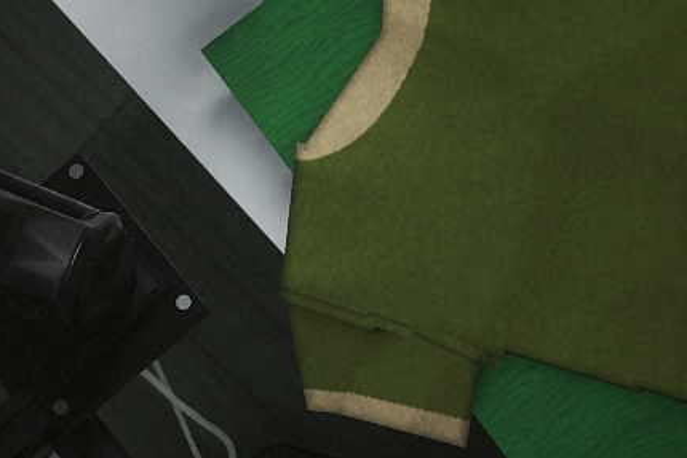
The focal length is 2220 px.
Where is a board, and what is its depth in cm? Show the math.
Pixel: (269, 69)
Edge pixels: (246, 111), (381, 10)
Apparent size = sqrt((381 - 246)^2 + (111 - 10)^2) = 169 px
Physical size ≈ 9.6 cm
Depth = focal length * physical size / apparent size = 2220 * 9.6 / 169 = 126.1 cm
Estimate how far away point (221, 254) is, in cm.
210.1
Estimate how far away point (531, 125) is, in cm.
122.2
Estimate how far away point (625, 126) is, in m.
1.212
